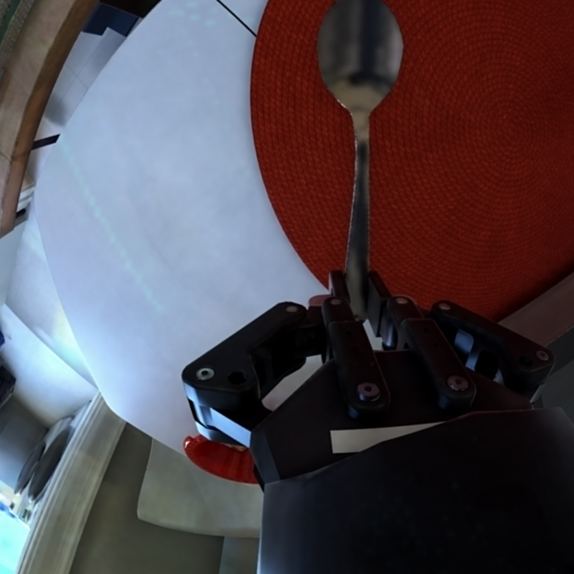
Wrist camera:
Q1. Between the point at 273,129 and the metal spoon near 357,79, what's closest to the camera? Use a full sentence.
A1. In the depth comparison of the point at 273,129 and the metal spoon near 357,79, the closer one is the metal spoon near 357,79.

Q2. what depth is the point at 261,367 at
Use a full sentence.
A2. The camera sees the point at 261,367 at a depth of 10.9 cm.

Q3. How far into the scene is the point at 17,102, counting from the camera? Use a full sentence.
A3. From the viewpoint of this photo, the point at 17,102 is 15.3 cm away.

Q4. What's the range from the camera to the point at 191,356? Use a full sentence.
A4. In camera coordinates, the point at 191,356 has a depth of 29.6 cm.

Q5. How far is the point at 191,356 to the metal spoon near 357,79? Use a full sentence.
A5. A straight line from the point at 191,356 to the metal spoon near 357,79 would be 27.6 cm long.

